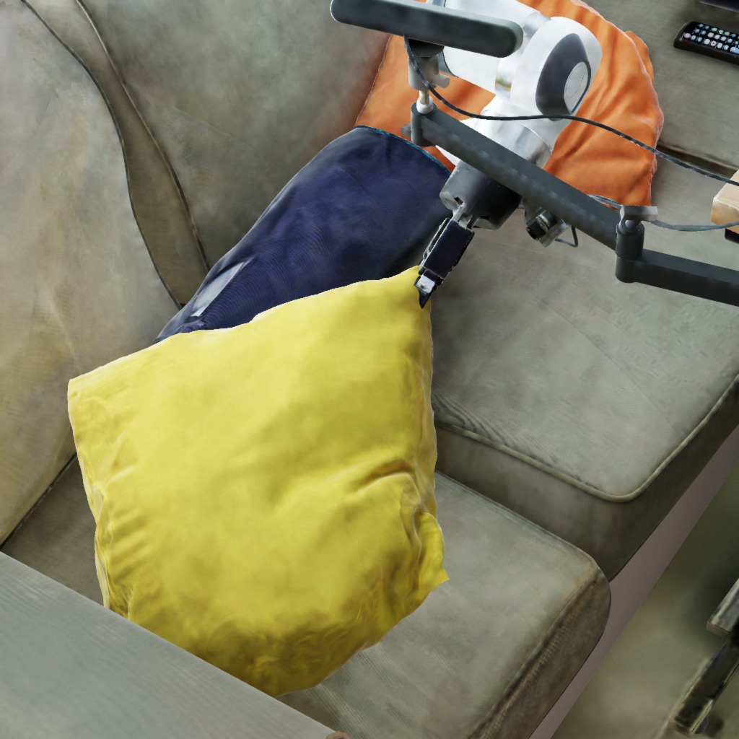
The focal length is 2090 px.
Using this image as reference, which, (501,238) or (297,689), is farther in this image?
(501,238)

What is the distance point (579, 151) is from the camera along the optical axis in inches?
105.28

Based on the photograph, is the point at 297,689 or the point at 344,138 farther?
the point at 344,138

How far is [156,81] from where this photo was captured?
242.8cm

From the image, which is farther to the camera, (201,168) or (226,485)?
(201,168)

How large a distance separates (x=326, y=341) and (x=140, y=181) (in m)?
0.458

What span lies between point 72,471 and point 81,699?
1.986 ft

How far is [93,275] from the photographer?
235.8 cm

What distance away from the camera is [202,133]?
2.476 m

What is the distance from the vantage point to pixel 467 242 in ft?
7.117

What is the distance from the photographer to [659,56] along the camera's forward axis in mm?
2907

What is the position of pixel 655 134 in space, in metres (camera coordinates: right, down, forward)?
(0.371, -0.305, 2.712)

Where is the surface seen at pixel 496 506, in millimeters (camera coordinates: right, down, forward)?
(148, 161, 2441)

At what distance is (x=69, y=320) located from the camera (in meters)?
2.317

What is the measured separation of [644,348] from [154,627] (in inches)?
30.52

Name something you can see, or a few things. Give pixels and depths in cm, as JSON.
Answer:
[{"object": "remote", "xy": [698, 41], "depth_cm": 289.8}, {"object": "yellow pillow", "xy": [325, 480], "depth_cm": 205.9}]

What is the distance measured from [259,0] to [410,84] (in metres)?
0.684

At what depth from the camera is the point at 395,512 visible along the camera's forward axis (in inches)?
80.56
